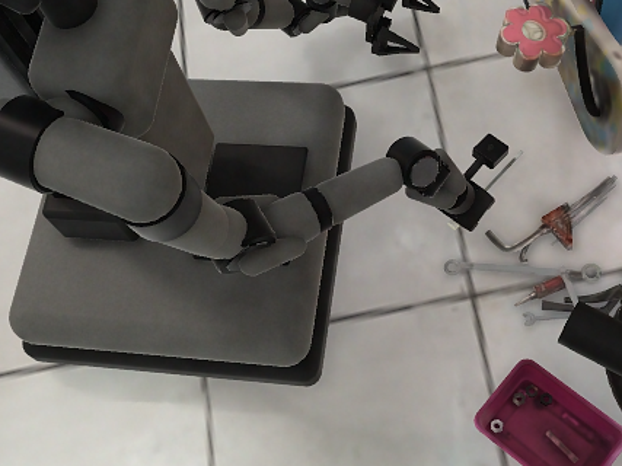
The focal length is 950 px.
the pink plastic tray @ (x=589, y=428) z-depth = 1.41 m
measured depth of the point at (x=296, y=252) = 1.26 m
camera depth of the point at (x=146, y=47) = 1.07 m
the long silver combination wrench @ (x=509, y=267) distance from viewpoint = 1.54 m
